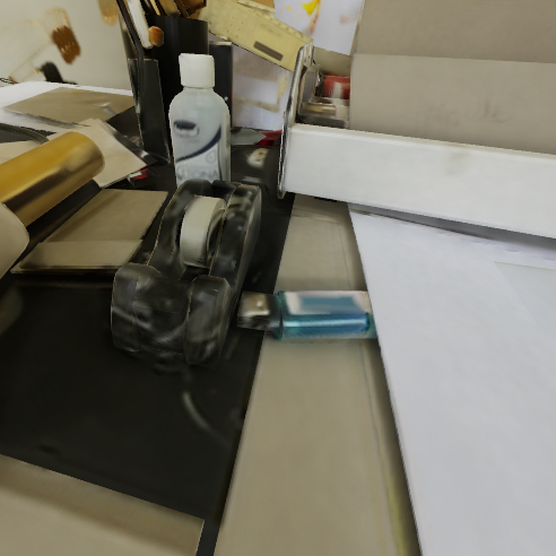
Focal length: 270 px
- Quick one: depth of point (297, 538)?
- The camera sees point (297, 538) at a depth of 9.0 cm.
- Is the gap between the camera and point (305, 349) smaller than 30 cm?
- yes
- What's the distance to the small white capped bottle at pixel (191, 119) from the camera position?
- The small white capped bottle at pixel (191, 119) has a depth from the camera of 14.5 cm.
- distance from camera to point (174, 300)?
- Point (174, 300) lies at roughly 10.2 cm from the camera.
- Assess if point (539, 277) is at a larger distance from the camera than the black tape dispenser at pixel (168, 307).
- yes
